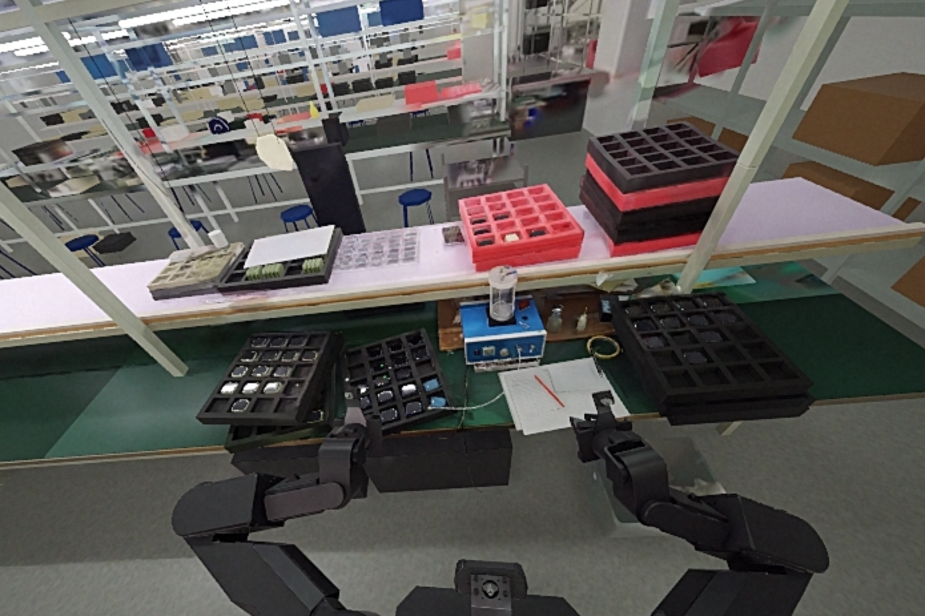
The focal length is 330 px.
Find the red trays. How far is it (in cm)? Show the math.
Location: (542, 214)
Edges: (464, 231), (569, 212)
Apparent size = sqrt((569 - 464)^2 + (231 - 212)^2) = 107 px
True size ≈ 34.4 cm
Depth = focal length * true size / apparent size = 330 * 34.4 / 107 = 106.1 cm
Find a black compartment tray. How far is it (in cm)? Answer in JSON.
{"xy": [760, 365], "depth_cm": 78.1}
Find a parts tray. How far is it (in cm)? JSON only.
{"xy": [173, 277], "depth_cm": 116.5}
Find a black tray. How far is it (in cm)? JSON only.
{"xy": [358, 358], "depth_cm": 115.1}
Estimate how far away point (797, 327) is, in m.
1.02
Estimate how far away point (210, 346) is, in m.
1.33
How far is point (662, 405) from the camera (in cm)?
78.4
